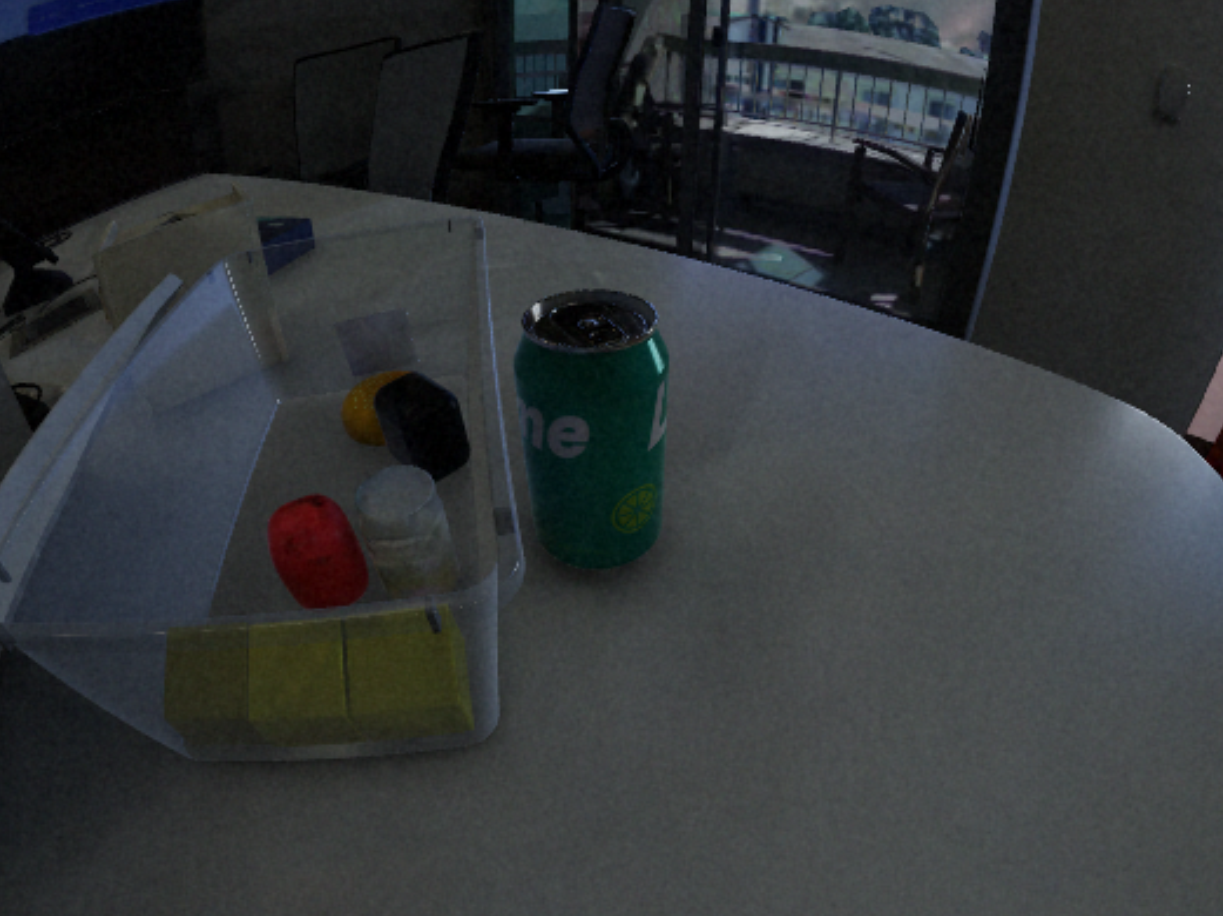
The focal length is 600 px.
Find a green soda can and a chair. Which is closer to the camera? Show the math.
Green soda can: at (623, 388), depth: about 22.2 cm
Chair: at (421, 81), depth: about 109.0 cm
Compare the depths: 22.2 < 109.0
Closer: green soda can
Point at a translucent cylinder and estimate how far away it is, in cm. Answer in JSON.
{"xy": [393, 539], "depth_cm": 22.7}
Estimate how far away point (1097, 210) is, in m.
1.17
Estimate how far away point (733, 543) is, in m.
0.30
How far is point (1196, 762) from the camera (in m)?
0.17
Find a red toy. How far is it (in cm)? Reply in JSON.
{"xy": [322, 576], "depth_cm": 22.2}
